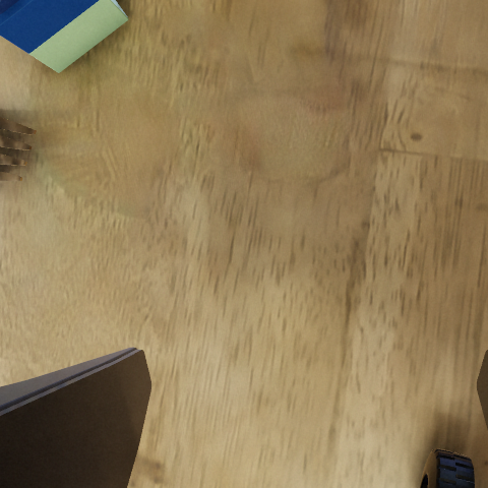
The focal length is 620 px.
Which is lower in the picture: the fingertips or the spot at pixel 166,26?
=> the fingertips
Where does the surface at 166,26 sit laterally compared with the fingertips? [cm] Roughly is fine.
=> 5 centimeters left
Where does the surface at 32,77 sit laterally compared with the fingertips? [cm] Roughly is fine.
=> 10 centimeters left
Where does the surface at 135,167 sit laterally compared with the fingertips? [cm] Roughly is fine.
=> 6 centimeters left
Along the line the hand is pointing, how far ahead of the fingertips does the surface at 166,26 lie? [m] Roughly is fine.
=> 0.14 meters
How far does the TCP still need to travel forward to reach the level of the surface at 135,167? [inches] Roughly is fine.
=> 4 inches
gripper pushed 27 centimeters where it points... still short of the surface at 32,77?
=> no
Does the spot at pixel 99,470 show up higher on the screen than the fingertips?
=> no
